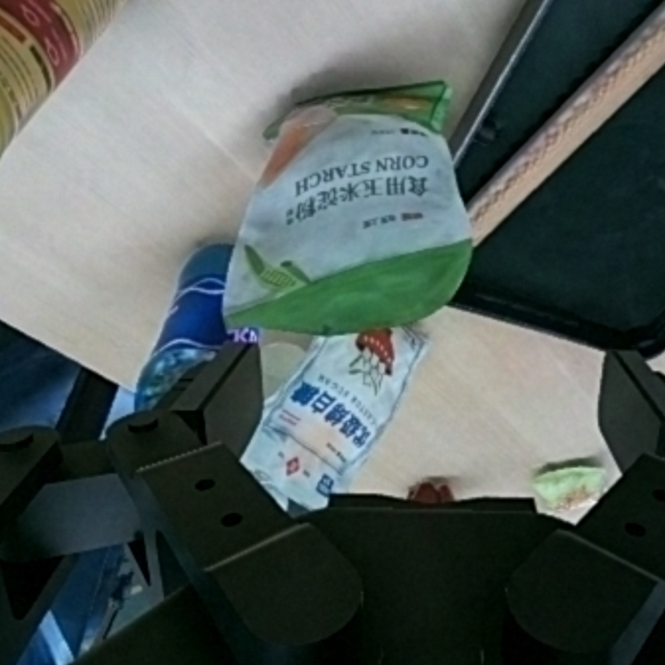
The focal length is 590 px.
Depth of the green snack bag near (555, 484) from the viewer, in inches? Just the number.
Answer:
28.4
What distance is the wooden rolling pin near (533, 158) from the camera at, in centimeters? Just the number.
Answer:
38.5
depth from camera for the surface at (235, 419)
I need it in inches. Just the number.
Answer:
5.4
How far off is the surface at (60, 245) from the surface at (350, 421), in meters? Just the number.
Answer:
0.263
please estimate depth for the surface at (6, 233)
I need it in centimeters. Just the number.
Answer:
49.0
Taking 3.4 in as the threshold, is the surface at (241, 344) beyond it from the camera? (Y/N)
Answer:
Y.
